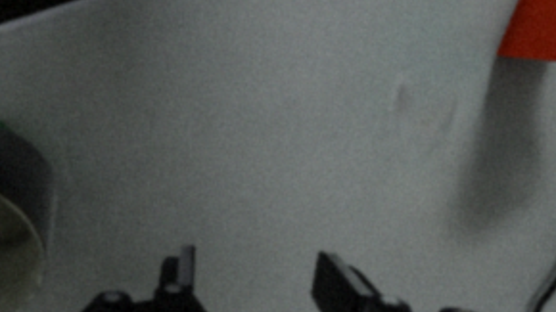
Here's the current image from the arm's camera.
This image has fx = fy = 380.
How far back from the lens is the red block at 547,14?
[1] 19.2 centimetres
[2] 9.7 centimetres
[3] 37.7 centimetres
3
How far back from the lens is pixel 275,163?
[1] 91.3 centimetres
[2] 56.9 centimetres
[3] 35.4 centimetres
3
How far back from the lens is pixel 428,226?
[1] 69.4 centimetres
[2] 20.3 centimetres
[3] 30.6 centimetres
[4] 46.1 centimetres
4
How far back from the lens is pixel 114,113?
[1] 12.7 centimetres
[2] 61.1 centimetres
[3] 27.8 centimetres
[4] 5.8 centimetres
3
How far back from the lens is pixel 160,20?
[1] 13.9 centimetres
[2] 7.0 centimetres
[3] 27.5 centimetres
3
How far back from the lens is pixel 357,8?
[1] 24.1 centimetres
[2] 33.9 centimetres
2
